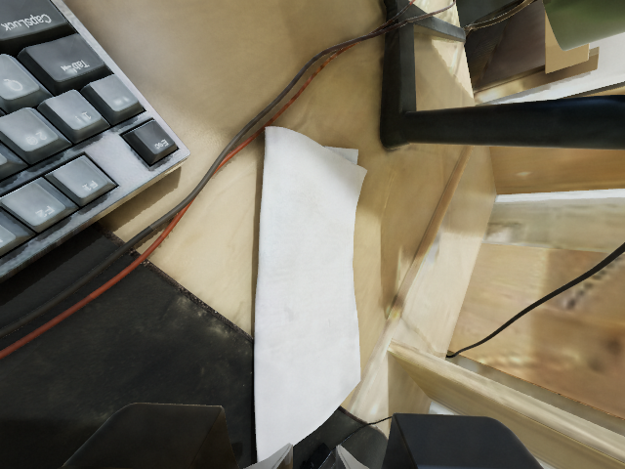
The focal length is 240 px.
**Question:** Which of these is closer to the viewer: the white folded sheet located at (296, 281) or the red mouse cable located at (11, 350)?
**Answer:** The red mouse cable.

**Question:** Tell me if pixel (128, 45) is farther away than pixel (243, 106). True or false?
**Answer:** False.

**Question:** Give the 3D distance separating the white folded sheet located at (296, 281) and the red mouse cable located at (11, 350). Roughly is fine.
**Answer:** About 17cm.

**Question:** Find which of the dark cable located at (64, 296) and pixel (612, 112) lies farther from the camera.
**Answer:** Pixel (612, 112).

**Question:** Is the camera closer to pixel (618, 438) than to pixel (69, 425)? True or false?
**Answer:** False.

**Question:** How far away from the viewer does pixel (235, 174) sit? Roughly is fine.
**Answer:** About 19cm.

